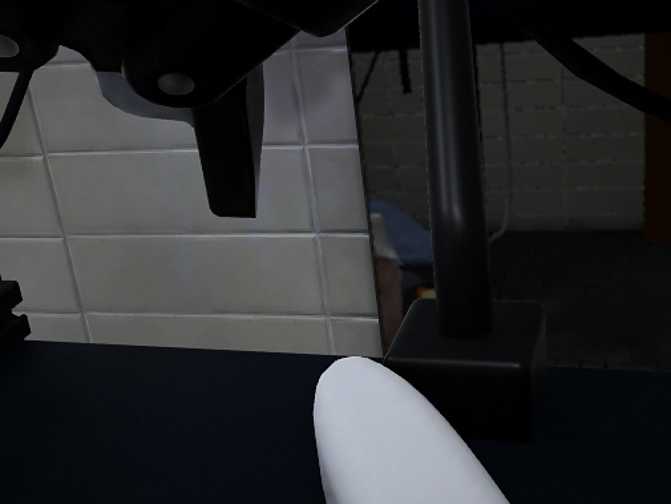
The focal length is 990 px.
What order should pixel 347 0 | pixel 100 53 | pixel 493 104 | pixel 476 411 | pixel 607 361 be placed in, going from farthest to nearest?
pixel 607 361, pixel 493 104, pixel 476 411, pixel 100 53, pixel 347 0

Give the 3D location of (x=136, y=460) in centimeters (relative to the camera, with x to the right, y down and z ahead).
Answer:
(-7.0, 7.3, 34.9)

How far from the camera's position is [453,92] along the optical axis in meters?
0.357

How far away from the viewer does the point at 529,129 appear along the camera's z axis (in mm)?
710

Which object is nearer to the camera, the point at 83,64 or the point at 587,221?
the point at 587,221

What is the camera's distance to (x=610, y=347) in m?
0.764

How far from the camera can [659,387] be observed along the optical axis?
13.92 inches

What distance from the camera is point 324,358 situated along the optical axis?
40.1 centimetres

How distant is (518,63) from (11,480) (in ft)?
1.547

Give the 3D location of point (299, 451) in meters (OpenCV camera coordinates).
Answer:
(-0.012, 0.069, 0.343)

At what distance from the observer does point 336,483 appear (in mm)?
270

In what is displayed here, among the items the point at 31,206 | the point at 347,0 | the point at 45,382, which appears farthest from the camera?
the point at 31,206

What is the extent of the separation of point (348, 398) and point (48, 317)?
650 mm

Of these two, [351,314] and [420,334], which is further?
[351,314]

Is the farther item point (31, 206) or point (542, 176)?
point (31, 206)

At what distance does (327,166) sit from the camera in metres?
0.767

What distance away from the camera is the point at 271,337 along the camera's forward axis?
2.771 feet

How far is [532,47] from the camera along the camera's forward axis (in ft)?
2.250

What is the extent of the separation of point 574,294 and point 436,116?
432 mm

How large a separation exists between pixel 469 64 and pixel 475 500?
0.582ft

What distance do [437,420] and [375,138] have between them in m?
0.475

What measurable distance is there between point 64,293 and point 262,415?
21.91 inches

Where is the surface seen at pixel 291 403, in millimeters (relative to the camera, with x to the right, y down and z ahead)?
(-16, 57, 372)
